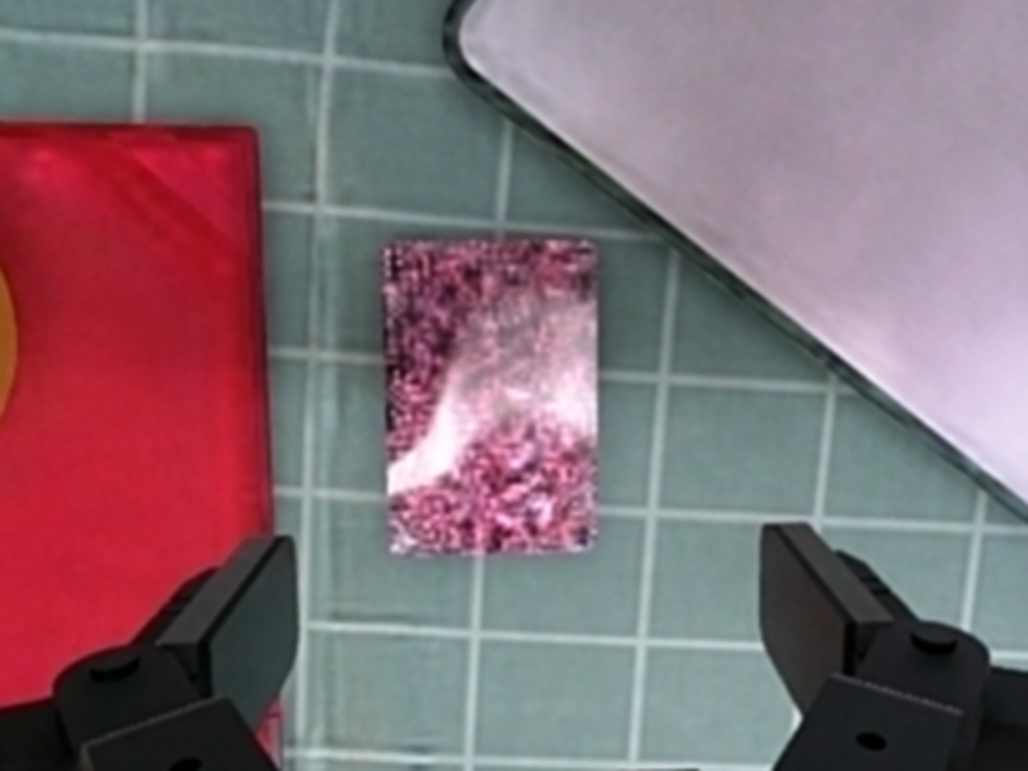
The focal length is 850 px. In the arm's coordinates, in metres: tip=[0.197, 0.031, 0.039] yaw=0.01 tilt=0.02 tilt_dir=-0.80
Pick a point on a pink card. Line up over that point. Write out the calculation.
Pink card: at (496, 324)
Where the gripper would land: (525, 433)
Offset right in the picture: about -0.007 m
Offset up in the picture: about 0.030 m
Picture right, in the arm's axes = (cos(yaw), sin(yaw)) = (cos(0.01), sin(0.01)) = (1.000, 0.010)
Picture up, in the arm's axes = (-sin(yaw), cos(yaw)) = (-0.010, 1.000)
Move = offset right * picture right + offset up * picture up = -0.007 * (1.000, 0.010) + 0.030 * (-0.010, 1.000) = (-0.007, 0.030) m
New position = tip + move = (0.197, 0.031) + (-0.007, 0.030) = (0.190, 0.061) m
Length of the move = sqrt((-0.007)^2 + 0.030^2) = 0.031 m
Lined up before the move (within 0.02 m)? 0.031 >= 0.02, so no
